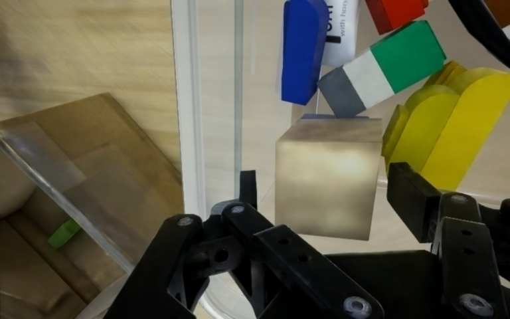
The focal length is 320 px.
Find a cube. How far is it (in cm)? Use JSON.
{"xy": [328, 203], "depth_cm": 16.9}
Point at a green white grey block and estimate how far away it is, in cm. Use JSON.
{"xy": [405, 68], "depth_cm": 19.7}
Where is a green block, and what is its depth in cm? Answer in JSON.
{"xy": [59, 236], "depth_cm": 38.9}
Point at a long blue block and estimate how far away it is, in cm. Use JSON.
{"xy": [302, 24], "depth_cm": 19.5}
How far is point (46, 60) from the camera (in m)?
0.326
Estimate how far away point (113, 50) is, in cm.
29.7
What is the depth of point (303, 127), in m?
0.189
